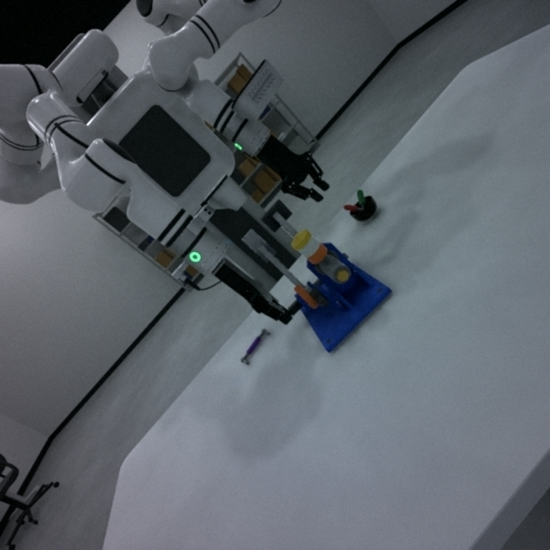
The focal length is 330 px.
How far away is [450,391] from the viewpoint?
11.27 inches

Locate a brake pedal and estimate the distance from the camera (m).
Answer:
(273, 215), 0.509 m

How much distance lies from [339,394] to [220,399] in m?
0.277

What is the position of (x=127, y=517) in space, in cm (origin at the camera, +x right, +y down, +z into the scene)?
(-24.5, 40.3, 55.1)

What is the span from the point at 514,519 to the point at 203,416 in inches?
18.77

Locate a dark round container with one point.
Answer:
(372, 203)

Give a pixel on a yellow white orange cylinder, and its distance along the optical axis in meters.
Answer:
[309, 241], 0.414 meters

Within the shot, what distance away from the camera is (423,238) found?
1.502 feet

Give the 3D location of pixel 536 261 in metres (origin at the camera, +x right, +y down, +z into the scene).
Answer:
(0.243, -0.013, 0.307)

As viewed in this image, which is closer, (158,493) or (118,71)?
(158,493)

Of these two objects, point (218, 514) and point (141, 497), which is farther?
point (141, 497)

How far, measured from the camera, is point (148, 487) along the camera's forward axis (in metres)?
0.567

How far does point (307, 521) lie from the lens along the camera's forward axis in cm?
30.5

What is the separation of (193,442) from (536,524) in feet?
2.598

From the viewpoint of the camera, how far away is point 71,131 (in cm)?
42.8

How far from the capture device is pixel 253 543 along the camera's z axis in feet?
1.093

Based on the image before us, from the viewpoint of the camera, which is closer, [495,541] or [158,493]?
[495,541]

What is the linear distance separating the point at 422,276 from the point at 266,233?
23.49 inches

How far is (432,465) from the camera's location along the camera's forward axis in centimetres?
25.8

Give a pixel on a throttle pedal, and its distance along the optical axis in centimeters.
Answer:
(265,251), 53.7 centimeters

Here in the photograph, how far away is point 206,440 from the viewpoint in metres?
0.527
